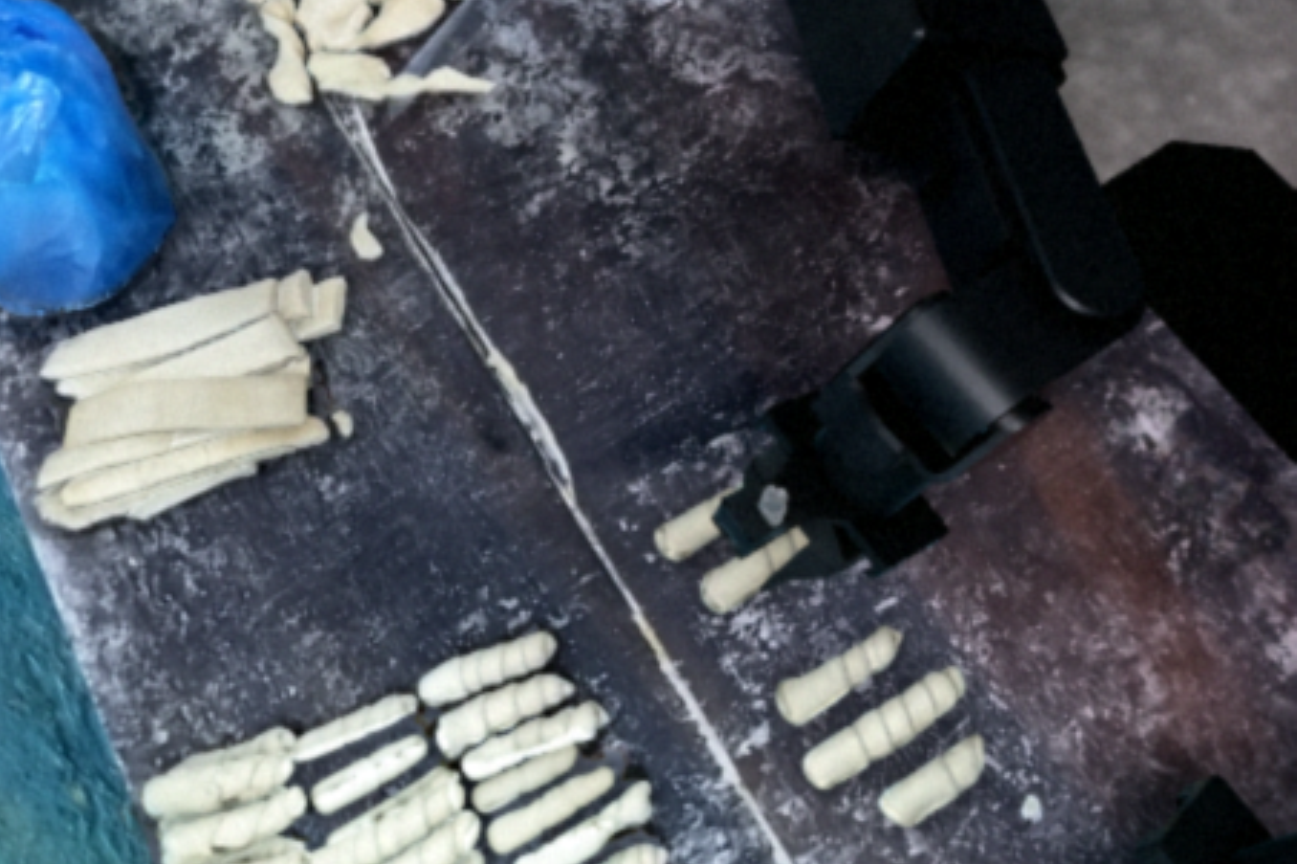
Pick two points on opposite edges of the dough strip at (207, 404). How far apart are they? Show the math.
Real size ≈ 16.6 cm
Endpoints: (69, 419), (306, 394)
Size in pixels = sqrt((306 - 69)^2 + (419 - 394)^2) = 238 px
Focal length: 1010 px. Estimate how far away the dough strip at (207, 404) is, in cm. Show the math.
Distance from the camera = focal length * real size / size in pixels = 1010 * 16.6 / 238 = 70.4 cm
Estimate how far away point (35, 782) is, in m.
0.562
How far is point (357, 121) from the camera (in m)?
0.760
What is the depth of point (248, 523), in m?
0.677
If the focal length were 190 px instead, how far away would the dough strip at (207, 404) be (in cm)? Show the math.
Distance from the camera = focal length * real size / size in pixels = 190 * 16.6 / 238 = 13.3 cm
